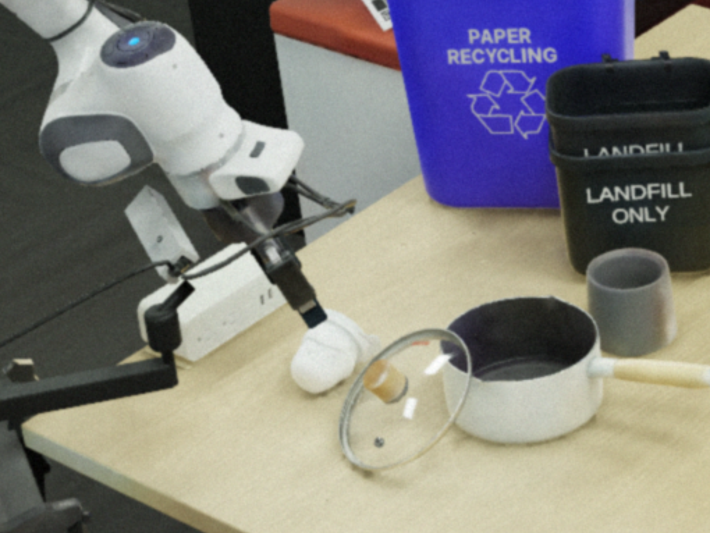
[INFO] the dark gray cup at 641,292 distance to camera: 3.03 metres
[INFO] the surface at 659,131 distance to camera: 3.09 metres
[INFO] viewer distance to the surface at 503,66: 3.25 metres
